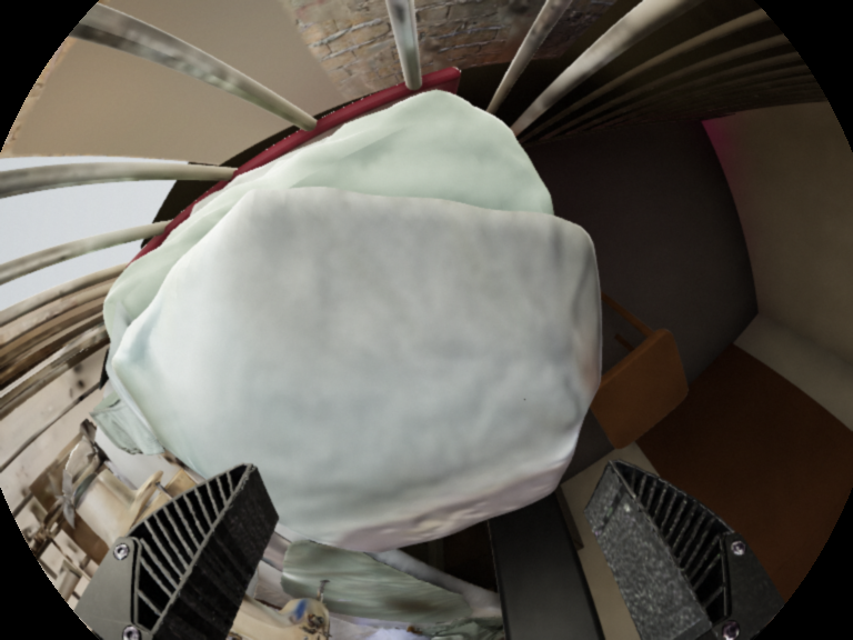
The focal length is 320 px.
1. Give me the fingertip distance to the point at 440,162. Answer in mm.
About 138 mm from the point at 440,162.
2. How far should the hand move laterally to line up with the pale garment @ 261,357 (mm)?
Probably 104 mm to the left.
3. Is the gripper's aim off the point at 355,310 by no more than 30 mm? Yes or no?
No
4. For alignment with the point at 177,405, would you move the gripper left or right?
Pretty sure it's left.
5. How far should I advance the hand so its fingertips are level with the pale garment @ 261,357 (mm)?
Still 75 mm.
6. If I want the jaws centered on the pale garment @ 261,357 vertically in the wrist view, how far up or down do I go (mm)?
I'd say 4 mm up.
